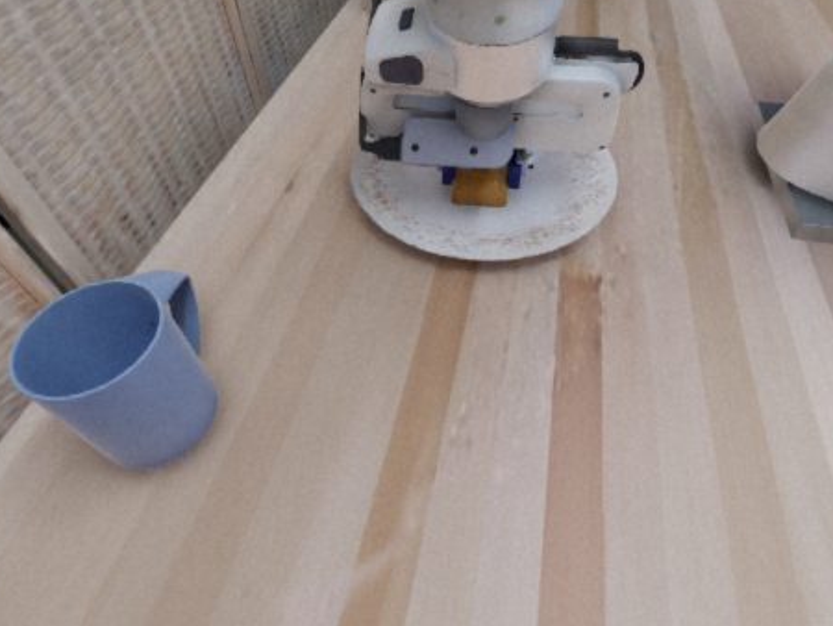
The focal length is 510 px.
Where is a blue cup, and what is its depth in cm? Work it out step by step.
Location: (111, 358)
Endpoints: (91, 283), (132, 468)
Size in pixels = √((132 − 91)² + (468 − 283)²) = 189 px
True size ≈ 11.7 cm
Depth = focal length × true size / size in pixels = 510 × 11.7 / 189 = 31.6 cm
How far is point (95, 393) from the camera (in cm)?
25.8
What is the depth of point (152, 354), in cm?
27.5
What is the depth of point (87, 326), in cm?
31.9
